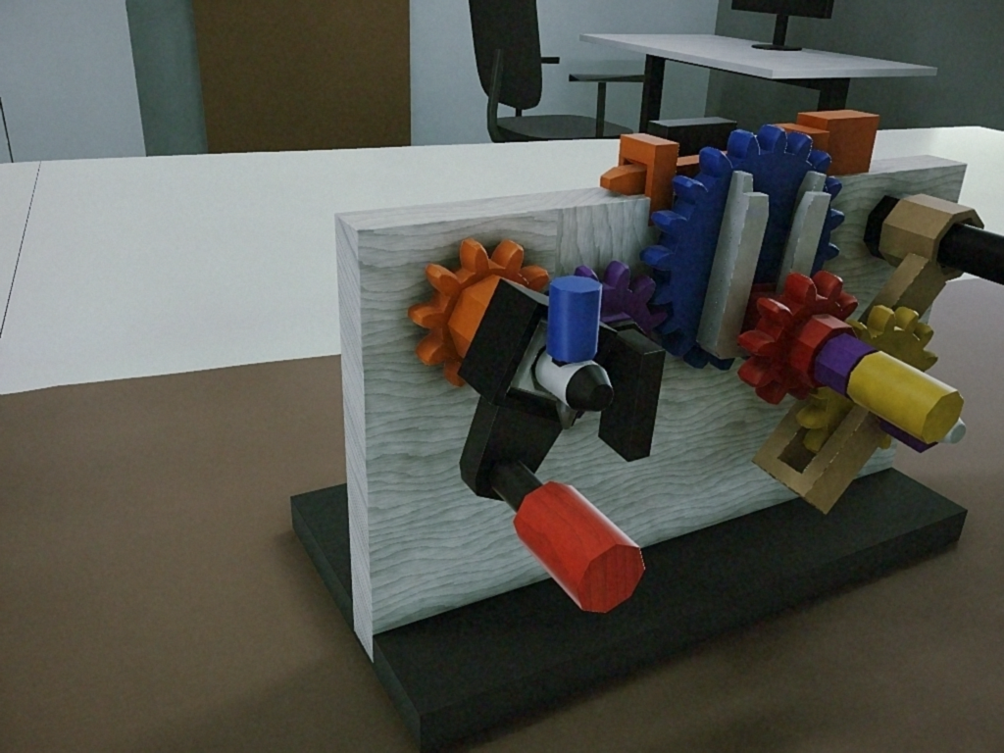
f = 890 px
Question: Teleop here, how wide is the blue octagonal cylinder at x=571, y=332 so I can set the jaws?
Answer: 0.016 m

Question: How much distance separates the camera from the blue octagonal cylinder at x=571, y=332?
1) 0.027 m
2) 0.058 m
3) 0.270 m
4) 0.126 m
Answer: 3) 0.270 m

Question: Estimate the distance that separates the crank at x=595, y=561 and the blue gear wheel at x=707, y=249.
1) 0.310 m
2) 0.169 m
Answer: 2) 0.169 m

